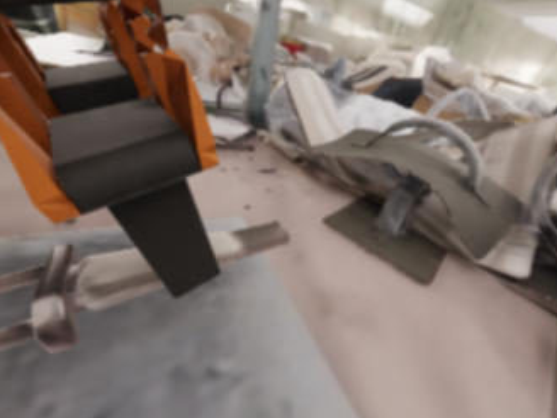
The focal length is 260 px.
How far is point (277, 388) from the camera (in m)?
0.110
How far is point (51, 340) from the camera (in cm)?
8.1
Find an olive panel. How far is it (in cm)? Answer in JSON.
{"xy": [486, 204], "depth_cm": 26.5}
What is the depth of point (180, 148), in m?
0.051
